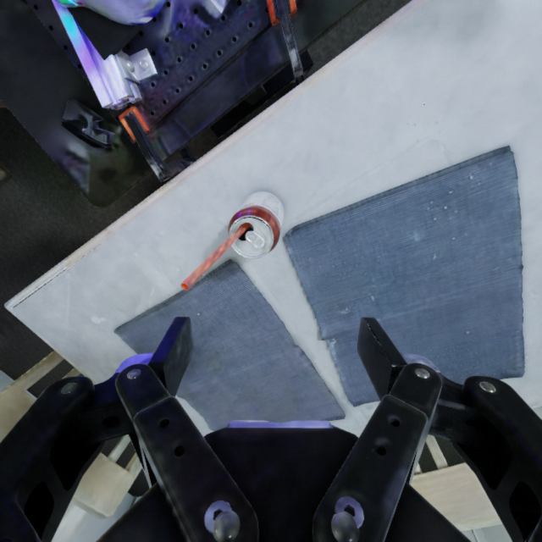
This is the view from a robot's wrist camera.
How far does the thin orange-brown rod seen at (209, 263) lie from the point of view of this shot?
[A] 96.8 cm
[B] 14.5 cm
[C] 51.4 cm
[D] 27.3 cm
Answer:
[D]
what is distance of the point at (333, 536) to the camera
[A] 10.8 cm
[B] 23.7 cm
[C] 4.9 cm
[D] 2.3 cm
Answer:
[C]
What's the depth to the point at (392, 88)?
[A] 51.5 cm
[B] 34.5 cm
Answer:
[B]
